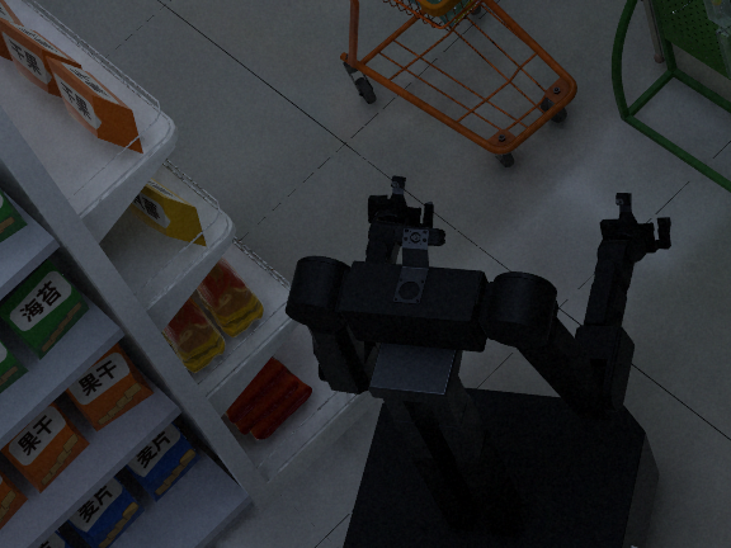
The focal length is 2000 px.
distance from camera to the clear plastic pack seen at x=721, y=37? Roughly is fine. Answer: about 4.3m
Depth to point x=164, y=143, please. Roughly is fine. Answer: about 3.8m
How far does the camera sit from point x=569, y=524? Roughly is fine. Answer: about 4.2m
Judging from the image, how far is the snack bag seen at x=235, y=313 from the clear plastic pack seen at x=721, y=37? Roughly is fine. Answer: about 1.2m
